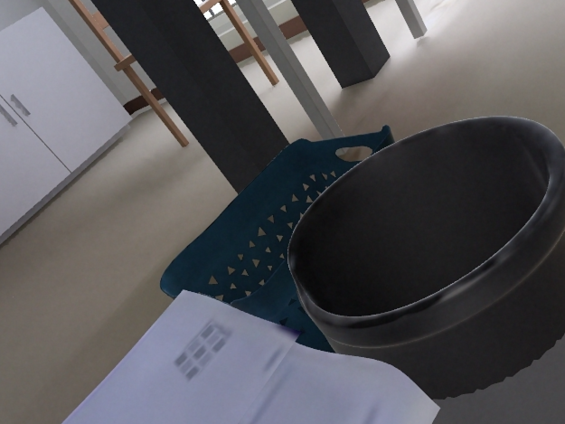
| foreground pick, pixel (471, 371) vs the wooden chair at (97, 18) | Pixel (471, 371) |
| foreground pick, pixel (453, 145) vs pixel (551, 253) | Pixel (551, 253) |
| foreground pick, pixel (405, 148) vs pixel (320, 177) | Pixel (405, 148) |
| foreground pick, pixel (194, 32) vs pixel (100, 16) | Pixel (194, 32) |
| 3D dist pixel (453, 145) to the wooden chair at (97, 18) | 84.4 inches |
